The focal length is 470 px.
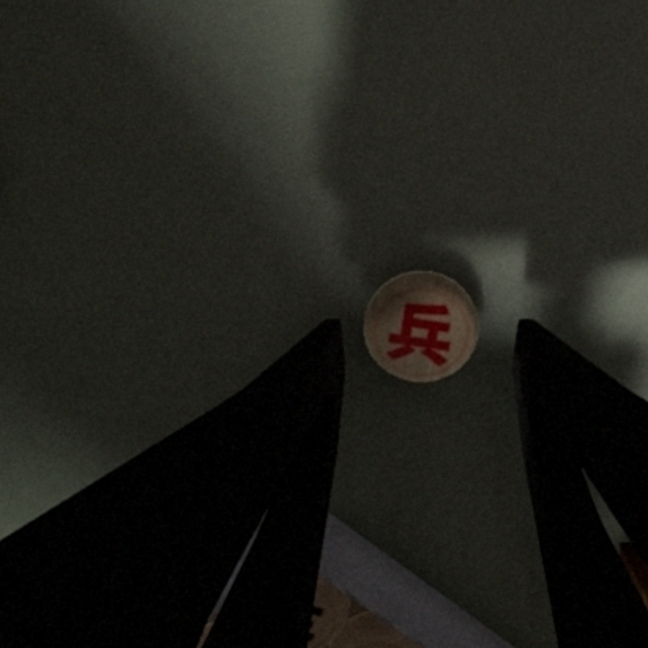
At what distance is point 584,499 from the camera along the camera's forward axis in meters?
0.073

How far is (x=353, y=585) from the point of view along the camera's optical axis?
124 millimetres

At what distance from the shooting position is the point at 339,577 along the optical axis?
0.405ft

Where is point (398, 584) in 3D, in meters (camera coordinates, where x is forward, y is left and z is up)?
(0.133, -0.023, -0.067)

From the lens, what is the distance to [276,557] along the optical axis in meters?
0.080

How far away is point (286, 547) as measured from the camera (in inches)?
3.16

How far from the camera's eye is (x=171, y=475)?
0.050 metres

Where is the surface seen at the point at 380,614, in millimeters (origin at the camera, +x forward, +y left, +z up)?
(123, -17, -68)

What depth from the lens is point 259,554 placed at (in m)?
0.081

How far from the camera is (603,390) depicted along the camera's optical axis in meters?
0.056

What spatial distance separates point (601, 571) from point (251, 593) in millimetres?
52

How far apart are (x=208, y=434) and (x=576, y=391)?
0.146 ft

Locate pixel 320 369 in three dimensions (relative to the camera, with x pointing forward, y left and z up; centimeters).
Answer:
(7.8, -0.1, -0.7)

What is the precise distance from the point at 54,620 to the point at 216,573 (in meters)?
0.013

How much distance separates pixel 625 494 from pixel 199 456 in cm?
4.4

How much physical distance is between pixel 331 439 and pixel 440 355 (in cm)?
3.3

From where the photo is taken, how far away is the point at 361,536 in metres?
0.138
